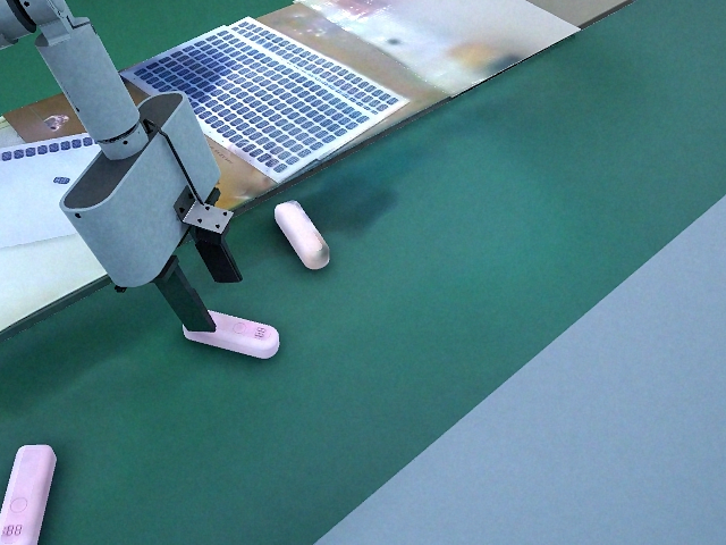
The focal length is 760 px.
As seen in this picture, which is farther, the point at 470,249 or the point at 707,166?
the point at 707,166

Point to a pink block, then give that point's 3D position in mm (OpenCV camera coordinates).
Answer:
(305, 249), at (-62, -25, 832)

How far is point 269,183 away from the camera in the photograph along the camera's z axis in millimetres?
917

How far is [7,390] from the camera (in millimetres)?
724

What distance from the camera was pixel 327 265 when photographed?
2.795ft

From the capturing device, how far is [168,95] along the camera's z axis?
659 mm

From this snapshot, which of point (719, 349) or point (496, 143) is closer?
point (719, 349)

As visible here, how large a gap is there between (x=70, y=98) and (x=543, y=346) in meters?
0.506

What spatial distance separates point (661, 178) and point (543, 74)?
0.258m

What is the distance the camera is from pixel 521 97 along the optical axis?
42.92 inches

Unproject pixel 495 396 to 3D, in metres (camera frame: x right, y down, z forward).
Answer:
(0.127, 0.119, 0.731)

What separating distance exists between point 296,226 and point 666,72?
665 millimetres

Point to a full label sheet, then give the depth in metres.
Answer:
(252, 93), 1.033 metres

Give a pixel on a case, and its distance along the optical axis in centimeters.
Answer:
(39,469), 64.5 centimeters

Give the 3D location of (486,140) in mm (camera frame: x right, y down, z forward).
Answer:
(165, -177, 1019)

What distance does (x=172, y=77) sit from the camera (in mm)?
1050

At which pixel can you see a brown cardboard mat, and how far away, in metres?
[338,43], 1.133 metres

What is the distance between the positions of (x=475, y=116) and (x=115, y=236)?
0.617m

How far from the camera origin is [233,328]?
0.754m

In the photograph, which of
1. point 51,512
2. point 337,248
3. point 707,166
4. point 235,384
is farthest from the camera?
point 707,166

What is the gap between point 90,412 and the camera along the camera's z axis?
2.337 feet
